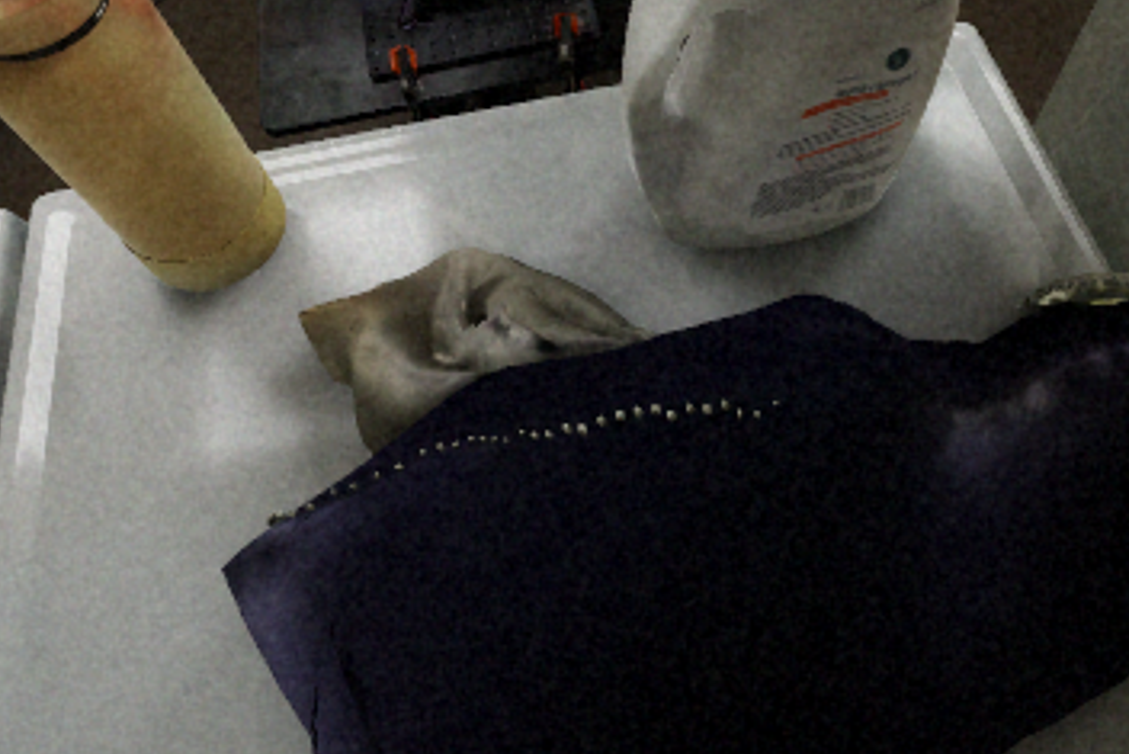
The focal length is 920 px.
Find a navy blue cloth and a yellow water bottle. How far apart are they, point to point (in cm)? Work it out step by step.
Navy blue cloth: pixel (649, 620), depth ~ 34.6 cm
Yellow water bottle: pixel (213, 226), depth ~ 54.6 cm
Difference across the image ~ 29.8 cm
Depth difference = 54.6 - 34.6 = 20.0 cm
Straight-line distance = sqrt(difference across the image**2 + depth difference**2) = sqrt(29.8**2 + 20.0**2) = 35.9 cm
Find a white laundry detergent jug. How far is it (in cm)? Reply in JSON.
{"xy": [825, 78], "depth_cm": 46.6}
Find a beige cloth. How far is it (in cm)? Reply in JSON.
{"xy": [492, 306], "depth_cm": 55.0}
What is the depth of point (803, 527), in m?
0.360
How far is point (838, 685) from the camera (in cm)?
36.8
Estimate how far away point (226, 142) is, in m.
0.530
